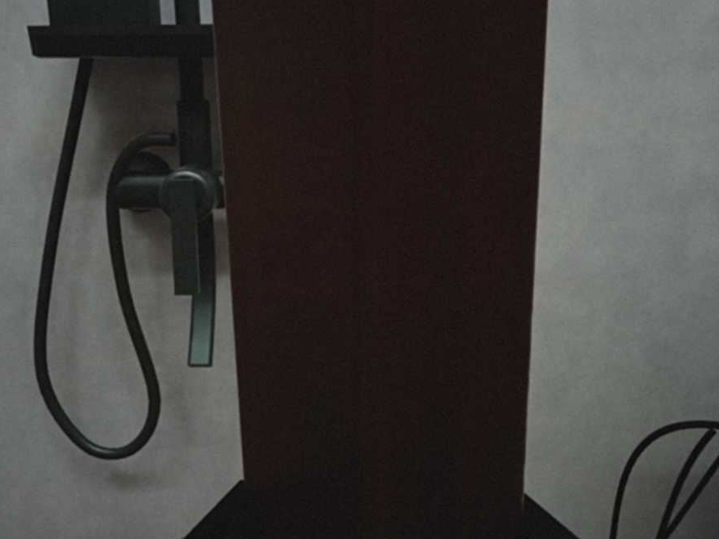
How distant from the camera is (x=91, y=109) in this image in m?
0.879

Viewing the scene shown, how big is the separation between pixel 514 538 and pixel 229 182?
0.241ft

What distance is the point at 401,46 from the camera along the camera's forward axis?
9.2cm

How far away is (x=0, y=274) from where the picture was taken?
0.935m

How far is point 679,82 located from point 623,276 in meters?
0.229

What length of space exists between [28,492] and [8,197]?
1.294 ft

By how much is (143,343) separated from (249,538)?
78.0cm

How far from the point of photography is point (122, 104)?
2.878 feet

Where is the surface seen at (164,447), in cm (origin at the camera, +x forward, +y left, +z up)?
(100.4, 25.0, -22.9)

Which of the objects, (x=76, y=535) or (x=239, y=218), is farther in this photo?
(x=76, y=535)

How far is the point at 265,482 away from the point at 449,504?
0.110ft

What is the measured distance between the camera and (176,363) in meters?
0.970

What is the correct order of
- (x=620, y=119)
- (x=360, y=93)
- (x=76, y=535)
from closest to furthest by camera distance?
(x=360, y=93), (x=620, y=119), (x=76, y=535)

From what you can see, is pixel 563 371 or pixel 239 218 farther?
pixel 563 371

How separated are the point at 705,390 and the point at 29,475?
86.7 centimetres

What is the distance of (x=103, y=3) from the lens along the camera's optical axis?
73.9 centimetres

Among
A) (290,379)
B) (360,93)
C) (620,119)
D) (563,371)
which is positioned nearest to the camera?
(360,93)

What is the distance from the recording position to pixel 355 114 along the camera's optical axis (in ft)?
0.304

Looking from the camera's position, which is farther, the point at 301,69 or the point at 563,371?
the point at 563,371

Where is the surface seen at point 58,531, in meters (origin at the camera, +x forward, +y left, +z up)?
(1.040, 0.400, -0.348)

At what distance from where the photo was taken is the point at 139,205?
83.1cm

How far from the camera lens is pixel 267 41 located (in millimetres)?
105

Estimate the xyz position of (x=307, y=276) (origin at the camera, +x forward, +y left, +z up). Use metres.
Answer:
(0.108, 0.007, -0.001)
